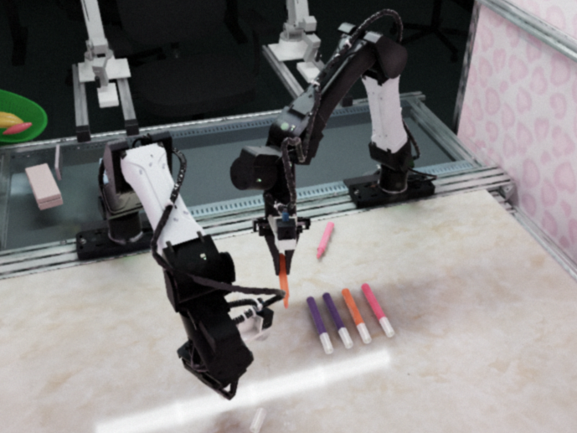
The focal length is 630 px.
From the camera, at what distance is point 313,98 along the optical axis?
3.620 feet

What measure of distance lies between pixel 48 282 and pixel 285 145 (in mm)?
595

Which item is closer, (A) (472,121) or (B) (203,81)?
(A) (472,121)

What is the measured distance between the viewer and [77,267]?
4.212 ft

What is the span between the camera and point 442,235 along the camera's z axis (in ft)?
4.465

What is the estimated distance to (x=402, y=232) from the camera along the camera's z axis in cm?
137.1

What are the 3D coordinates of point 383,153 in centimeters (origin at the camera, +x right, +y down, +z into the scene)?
(21.0, -13.8, 136.3)

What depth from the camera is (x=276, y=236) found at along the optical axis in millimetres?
1049

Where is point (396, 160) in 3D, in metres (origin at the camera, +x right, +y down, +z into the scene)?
(0.238, -0.123, 1.365)

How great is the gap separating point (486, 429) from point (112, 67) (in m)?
1.470

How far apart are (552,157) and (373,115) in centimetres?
43.1

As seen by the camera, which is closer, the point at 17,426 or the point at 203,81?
the point at 17,426

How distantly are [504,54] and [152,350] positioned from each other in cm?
104.9

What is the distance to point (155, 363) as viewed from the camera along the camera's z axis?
1086 mm

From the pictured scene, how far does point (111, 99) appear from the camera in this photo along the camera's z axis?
1.761 meters

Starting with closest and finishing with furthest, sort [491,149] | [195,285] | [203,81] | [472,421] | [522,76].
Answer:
[195,285], [472,421], [522,76], [491,149], [203,81]

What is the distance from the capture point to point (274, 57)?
6.825 feet
